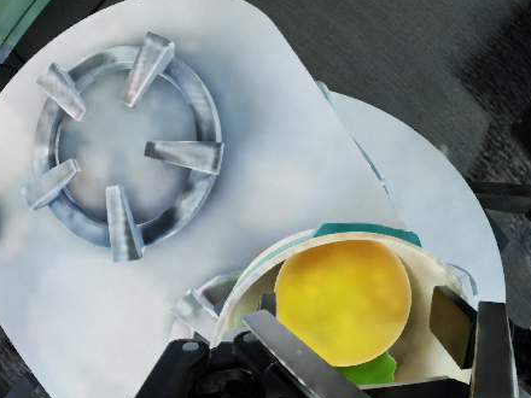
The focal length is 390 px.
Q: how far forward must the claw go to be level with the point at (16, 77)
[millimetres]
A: Still 86 mm.
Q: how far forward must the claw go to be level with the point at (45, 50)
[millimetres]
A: Still 87 mm.
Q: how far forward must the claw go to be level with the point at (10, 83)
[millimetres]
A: Still 86 mm.
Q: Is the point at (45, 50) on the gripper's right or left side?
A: That's left.
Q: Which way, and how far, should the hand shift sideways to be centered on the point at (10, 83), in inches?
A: About 9.3 in left.
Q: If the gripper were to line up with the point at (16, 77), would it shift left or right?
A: Left for the point at (16, 77).
